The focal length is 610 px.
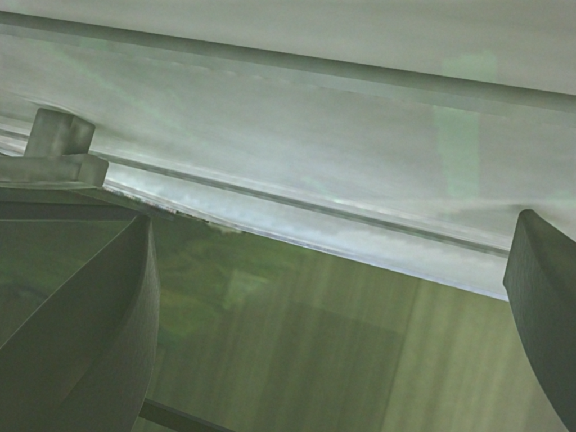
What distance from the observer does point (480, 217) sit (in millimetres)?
145

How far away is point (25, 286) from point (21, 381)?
3.735 feet

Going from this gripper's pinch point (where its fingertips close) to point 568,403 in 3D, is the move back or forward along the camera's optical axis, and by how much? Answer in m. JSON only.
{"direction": "back", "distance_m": 0.021}

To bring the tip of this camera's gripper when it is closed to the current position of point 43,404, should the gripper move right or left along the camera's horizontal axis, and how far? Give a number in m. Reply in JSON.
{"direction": "left", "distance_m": 0.038}

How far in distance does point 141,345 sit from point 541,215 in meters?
0.08

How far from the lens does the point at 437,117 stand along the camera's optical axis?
0.07 metres

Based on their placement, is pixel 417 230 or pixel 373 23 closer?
pixel 373 23

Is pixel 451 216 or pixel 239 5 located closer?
pixel 239 5

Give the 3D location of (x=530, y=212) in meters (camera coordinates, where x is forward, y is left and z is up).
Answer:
(0.113, -0.045, 0.001)

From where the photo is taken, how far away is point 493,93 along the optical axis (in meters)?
0.07

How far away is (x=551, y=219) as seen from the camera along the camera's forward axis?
122 millimetres

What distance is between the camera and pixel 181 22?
0.07 meters

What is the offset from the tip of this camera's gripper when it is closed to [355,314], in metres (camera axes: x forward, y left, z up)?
(0.798, -0.093, -0.137)

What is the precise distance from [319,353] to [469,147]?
2.835 ft

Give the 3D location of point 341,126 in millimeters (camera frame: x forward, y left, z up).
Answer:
(93, -8, 14)

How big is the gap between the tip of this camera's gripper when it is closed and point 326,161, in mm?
24

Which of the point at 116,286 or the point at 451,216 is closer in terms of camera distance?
the point at 116,286

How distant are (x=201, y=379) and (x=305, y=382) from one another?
0.574 feet

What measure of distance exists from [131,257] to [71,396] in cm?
2.8

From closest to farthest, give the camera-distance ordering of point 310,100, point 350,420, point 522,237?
point 310,100 < point 522,237 < point 350,420

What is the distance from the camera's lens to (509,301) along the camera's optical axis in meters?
0.12

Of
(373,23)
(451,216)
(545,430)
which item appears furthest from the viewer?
(545,430)

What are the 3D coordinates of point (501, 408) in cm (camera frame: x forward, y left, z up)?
(82.8, -28.9, -26.1)

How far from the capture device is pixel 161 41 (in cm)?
8.3

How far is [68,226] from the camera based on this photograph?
1.11 metres

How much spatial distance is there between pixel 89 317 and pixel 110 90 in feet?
0.16

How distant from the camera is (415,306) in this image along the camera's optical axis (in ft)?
2.91
